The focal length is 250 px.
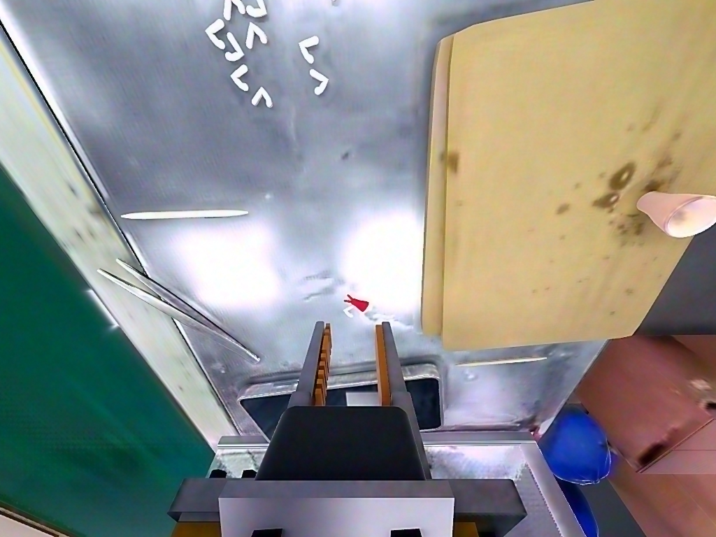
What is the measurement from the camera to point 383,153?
11.3cm

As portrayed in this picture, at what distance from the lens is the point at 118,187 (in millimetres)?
122

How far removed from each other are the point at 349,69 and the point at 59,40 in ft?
0.364

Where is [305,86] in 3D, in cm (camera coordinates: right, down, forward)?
(-2.2, -7.4, 10.0)

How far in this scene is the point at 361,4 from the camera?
0.088 m

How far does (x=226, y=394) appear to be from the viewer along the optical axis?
214mm

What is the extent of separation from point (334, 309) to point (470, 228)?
95 millimetres

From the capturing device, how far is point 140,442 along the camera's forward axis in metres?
0.273

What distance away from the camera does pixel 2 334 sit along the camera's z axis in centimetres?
18.5

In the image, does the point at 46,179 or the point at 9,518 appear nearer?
the point at 46,179

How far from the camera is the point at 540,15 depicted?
0.081 metres

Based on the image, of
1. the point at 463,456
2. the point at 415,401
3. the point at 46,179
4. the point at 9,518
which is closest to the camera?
the point at 46,179

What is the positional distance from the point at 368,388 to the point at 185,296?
144mm

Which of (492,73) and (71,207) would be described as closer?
(492,73)

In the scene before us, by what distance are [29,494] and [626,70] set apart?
0.757 meters

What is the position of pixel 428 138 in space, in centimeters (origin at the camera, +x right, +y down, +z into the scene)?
(3.1, -5.7, 10.8)

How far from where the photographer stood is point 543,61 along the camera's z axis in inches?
3.44

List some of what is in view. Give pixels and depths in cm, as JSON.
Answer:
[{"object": "pale pink cap", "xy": [664, 208], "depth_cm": 9.6}, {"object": "wooden toothpick", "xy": [203, 215], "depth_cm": 12.6}, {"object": "metal tweezers", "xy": [198, 319], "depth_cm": 16.6}]
